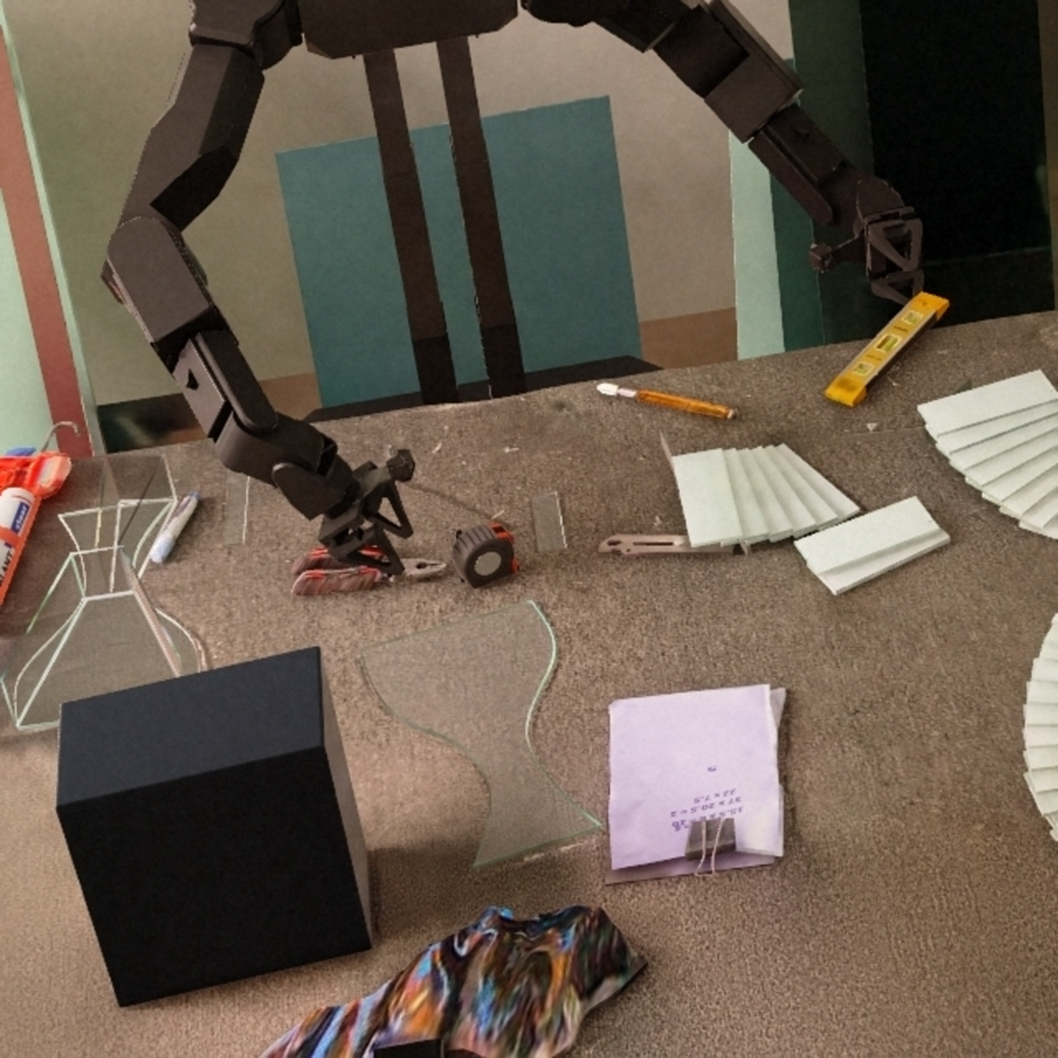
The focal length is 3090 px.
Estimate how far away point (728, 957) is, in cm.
309.7
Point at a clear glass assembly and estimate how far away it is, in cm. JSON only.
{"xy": [81, 612], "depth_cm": 360.3}
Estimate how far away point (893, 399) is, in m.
3.723
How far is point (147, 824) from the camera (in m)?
2.985
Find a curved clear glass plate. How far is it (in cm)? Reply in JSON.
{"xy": [509, 665], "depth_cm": 344.7}
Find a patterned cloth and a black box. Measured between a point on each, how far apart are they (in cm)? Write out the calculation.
Patterned cloth: at (509, 999), depth: about 305.6 cm
Black box: at (166, 863), depth: about 302.4 cm
Gap in the image plane: about 36.3 cm
Depth gap = 305.6 - 302.4 = 3.2 cm
Distance = sqrt(gap in the image plane^2 + depth gap^2) = sqrt(36.3^2 + 3.2^2) = 36.4 cm
